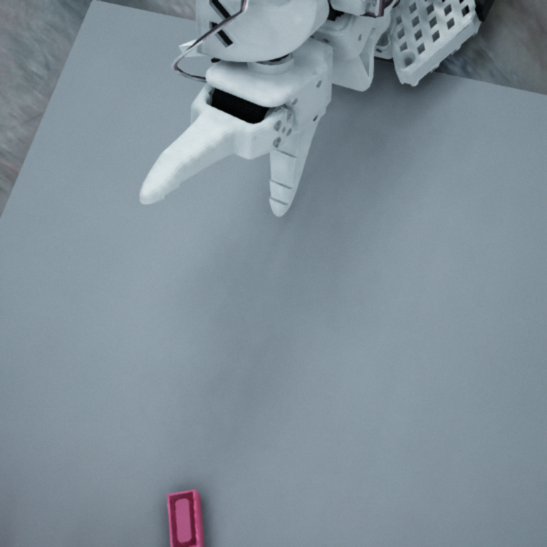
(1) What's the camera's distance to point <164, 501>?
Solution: 106.0 cm
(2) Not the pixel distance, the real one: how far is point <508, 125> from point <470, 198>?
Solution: 4.8 cm
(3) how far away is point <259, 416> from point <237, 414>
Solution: 1.3 cm
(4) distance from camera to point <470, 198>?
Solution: 107.7 cm
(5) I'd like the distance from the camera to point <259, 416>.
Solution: 106.3 cm
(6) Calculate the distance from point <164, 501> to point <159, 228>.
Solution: 16.3 cm
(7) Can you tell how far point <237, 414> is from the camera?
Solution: 106.7 cm
